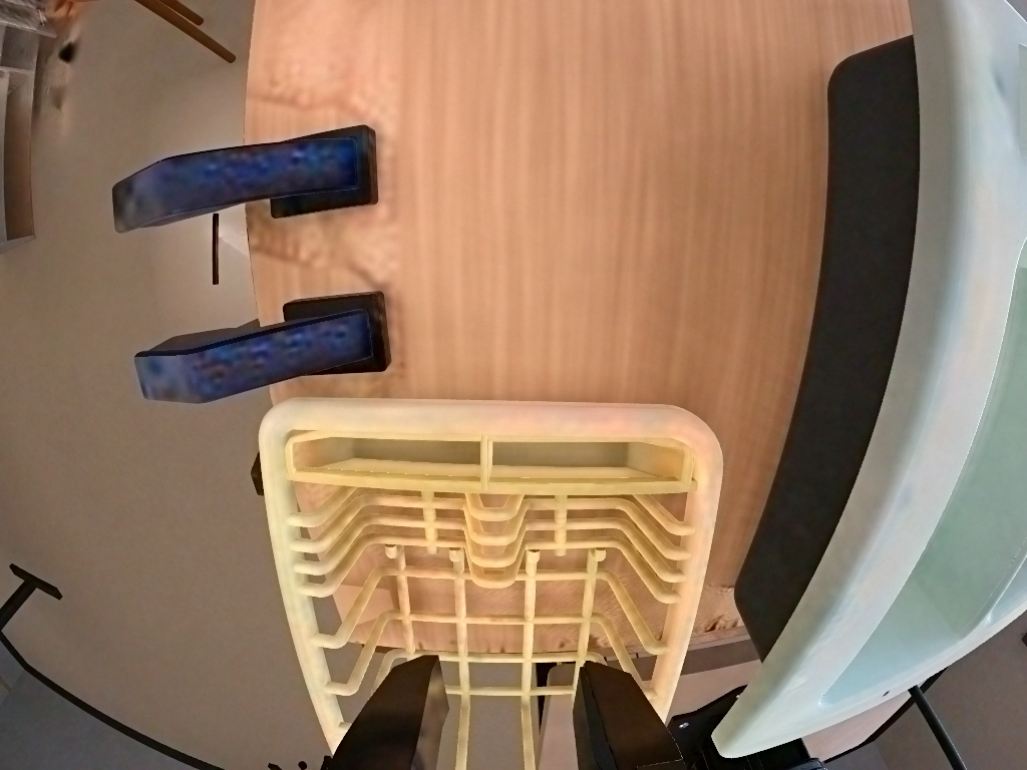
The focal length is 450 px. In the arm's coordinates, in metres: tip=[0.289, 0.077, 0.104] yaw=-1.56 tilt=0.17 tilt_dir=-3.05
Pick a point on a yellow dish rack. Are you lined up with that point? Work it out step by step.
Yellow dish rack: at (670, 439)
Going straight down, the gripper lands at: (509, 575)
Gap right in the picture ≈ 0.043 m
Gap up in the picture ≈ 0.056 m
Picture right, in the arm's axes = (cos(yaw), sin(yaw)) = (cos(-1.56), sin(-1.56)) = (0.011, -1.000)
Picture up, in the arm's axes = (-sin(yaw), cos(yaw)) = (1.000, 0.011)
Move = gap right × picture right + gap up × picture up = 0.043 × (0.011, -1.000) + 0.056 × (1.000, 0.011) = (0.056, -0.042) m
Goal = tip + move = (0.289, 0.077) + (0.056, -0.042) = (0.345, 0.035) m
Length of the move = √(0.056² + (-0.042)²) = 0.070 m
Lined up (within 0.02 m)? 0.070 ≥ 0.02, so no
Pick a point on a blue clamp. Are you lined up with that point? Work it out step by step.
Blue clamp: at (209, 187)
Going straight down, the gripper lands at: (509, 575)
Gap right in the picture ≈ -0.076 m
Gap up in the picture ≈ 0.125 m
Picture right, in the arm's axes = (cos(yaw), sin(yaw)) = (cos(-1.56), sin(-1.56)) = (0.011, -1.000)
Picture up, in the arm's axes = (-sin(yaw), cos(yaw)) = (1.000, 0.011)
Move = gap right × picture right + gap up × picture up = -0.076 × (0.011, -1.000) + 0.125 × (1.000, 0.011) = (0.124, 0.077) m
Goal = tip + move = (0.289, 0.077) + (0.124, 0.077) = (0.413, 0.154) m
Length of the move = √(0.124² + 0.077²) = 0.146 m
Lined up (within 0.02 m)? 0.146 ≥ 0.02, so no
